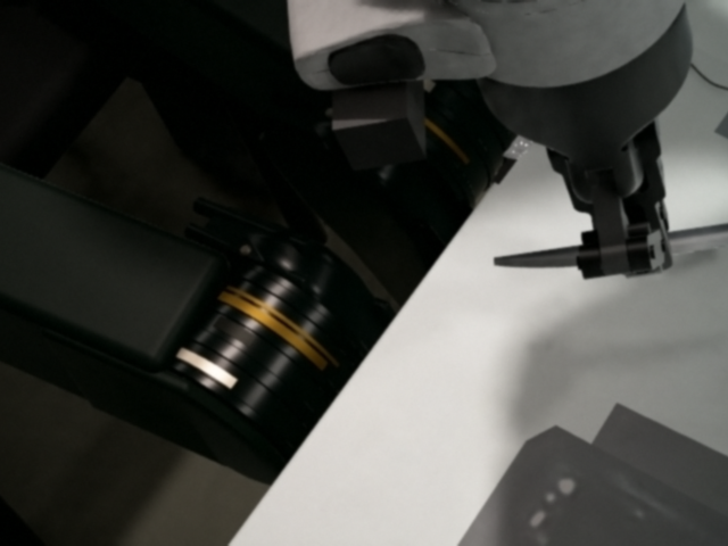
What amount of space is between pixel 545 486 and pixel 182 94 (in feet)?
3.006

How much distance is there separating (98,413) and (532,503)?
989 millimetres

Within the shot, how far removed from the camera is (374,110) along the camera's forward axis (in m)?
0.687

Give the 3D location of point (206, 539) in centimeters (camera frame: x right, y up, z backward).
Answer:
(-12.6, -21.4, -170.7)

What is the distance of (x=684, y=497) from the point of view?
0.830 metres

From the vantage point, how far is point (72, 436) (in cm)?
178.5

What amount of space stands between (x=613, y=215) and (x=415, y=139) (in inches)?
3.21

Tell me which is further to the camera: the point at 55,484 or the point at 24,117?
the point at 55,484

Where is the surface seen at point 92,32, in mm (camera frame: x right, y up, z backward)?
(-184, 163, -1446)

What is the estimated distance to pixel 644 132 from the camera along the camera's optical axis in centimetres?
73.9

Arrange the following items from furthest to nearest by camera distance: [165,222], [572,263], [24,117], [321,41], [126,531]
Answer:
1. [165,222]
2. [126,531]
3. [24,117]
4. [572,263]
5. [321,41]

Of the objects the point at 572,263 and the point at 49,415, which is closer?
the point at 572,263

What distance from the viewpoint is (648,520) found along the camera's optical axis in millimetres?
829

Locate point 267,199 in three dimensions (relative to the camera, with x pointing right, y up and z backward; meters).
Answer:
(-0.084, 0.064, -1.856)

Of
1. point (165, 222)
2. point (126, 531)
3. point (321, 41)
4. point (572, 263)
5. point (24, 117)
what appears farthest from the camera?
point (165, 222)

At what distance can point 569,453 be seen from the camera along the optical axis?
0.851 m

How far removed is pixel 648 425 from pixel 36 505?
3.271 feet

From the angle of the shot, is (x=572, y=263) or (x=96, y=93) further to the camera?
(x=96, y=93)

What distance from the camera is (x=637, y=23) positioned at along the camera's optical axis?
65.6 cm

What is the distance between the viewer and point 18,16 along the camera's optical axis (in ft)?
4.818

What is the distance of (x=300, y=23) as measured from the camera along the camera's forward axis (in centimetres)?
68.4

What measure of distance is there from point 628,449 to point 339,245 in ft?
3.221

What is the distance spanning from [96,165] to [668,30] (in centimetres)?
127.9
